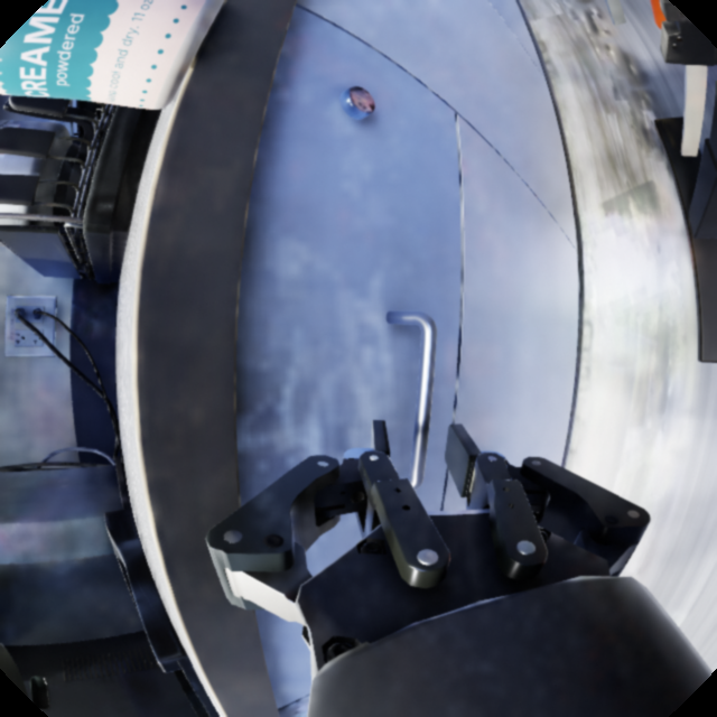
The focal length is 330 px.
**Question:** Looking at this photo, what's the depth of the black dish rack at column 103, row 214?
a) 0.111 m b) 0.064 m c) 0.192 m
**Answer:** c

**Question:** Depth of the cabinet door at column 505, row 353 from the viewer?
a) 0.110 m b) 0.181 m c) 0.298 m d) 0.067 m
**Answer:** c

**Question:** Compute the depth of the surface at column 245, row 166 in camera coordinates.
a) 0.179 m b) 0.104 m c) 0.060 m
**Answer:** b

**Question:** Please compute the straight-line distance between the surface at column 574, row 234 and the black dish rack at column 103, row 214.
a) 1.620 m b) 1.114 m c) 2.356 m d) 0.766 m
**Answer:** d

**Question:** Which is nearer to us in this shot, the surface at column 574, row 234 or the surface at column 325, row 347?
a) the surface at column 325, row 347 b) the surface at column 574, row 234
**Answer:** a

